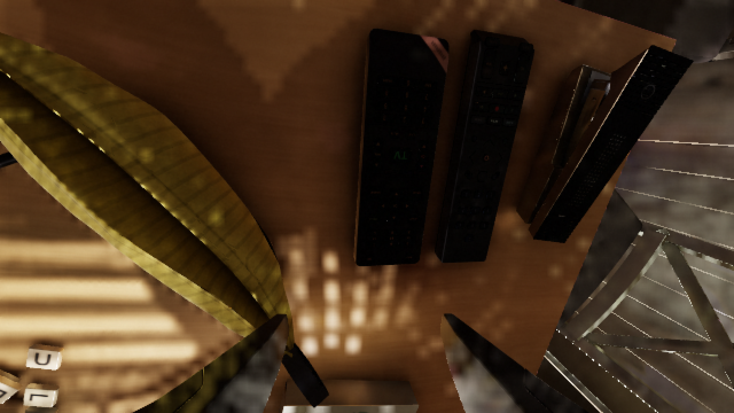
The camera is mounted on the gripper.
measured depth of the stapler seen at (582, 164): 194 millimetres
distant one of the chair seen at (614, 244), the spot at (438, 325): The chair seen at (614, 244)
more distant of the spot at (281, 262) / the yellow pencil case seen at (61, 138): The spot at (281, 262)
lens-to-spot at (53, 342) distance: 198 millimetres
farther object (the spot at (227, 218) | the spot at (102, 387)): The spot at (102, 387)
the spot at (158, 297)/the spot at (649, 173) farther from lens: The spot at (649, 173)
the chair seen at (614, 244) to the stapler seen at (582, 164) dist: 639 millimetres
